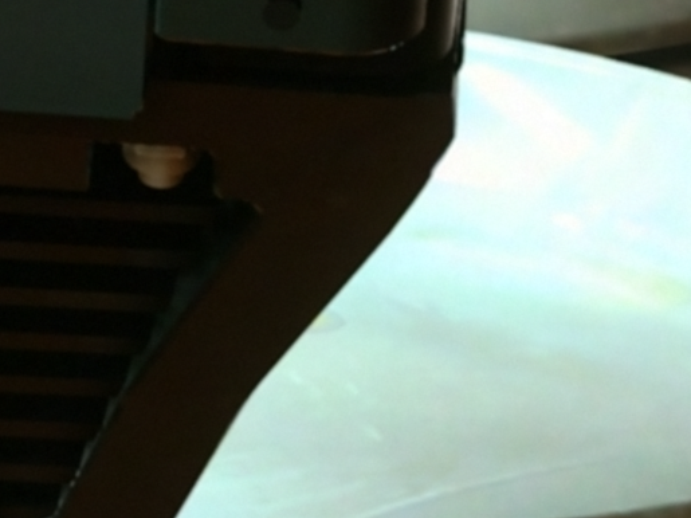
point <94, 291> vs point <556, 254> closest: point <94, 291>
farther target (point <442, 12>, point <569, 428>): point <569, 428>
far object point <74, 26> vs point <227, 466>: point <227, 466>
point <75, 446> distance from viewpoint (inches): 21.3
